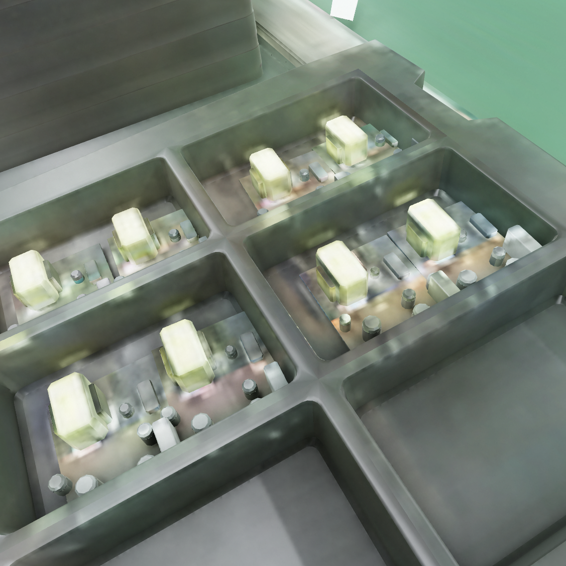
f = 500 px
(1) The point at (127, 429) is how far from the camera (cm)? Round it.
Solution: About 17 centimetres.
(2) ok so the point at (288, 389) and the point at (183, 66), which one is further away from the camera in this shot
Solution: The farther one is the point at (183, 66).
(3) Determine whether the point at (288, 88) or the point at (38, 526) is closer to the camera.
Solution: That's the point at (38, 526).
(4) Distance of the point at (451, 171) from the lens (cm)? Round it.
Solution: Roughly 21 centimetres.
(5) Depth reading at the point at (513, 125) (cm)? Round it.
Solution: Looks like 29 centimetres.
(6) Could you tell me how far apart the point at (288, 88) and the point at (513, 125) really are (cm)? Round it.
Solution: Around 13 centimetres.
